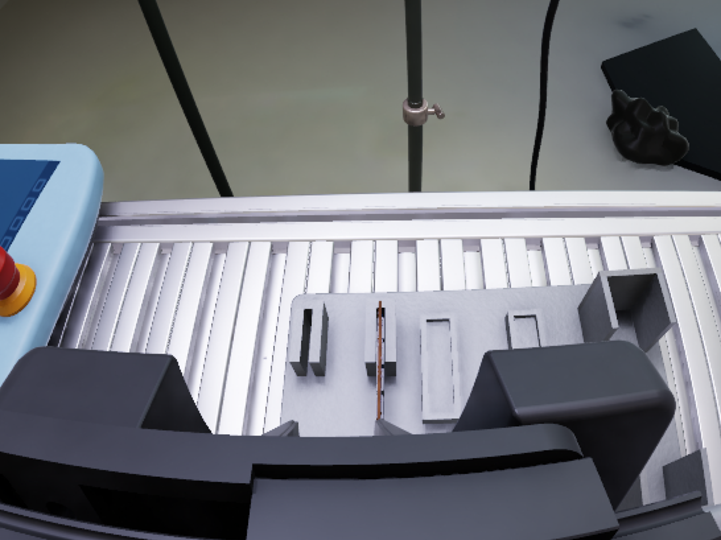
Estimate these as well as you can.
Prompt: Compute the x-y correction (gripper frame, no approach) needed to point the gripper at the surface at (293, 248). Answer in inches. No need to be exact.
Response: left by 1in, down by 1in

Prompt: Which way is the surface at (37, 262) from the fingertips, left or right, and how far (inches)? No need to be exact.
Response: left by 7in

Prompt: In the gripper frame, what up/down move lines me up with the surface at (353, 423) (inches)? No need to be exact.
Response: down by 3in

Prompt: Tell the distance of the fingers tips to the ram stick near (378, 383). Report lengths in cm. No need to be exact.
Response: around 7cm

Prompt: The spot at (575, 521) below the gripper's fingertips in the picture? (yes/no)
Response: yes

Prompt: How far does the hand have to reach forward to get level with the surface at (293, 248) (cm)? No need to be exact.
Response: around 17cm

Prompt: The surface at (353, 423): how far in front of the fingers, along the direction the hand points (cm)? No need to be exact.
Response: around 6cm

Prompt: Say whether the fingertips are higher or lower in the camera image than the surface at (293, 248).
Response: lower

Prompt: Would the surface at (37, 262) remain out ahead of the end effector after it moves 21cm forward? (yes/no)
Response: no

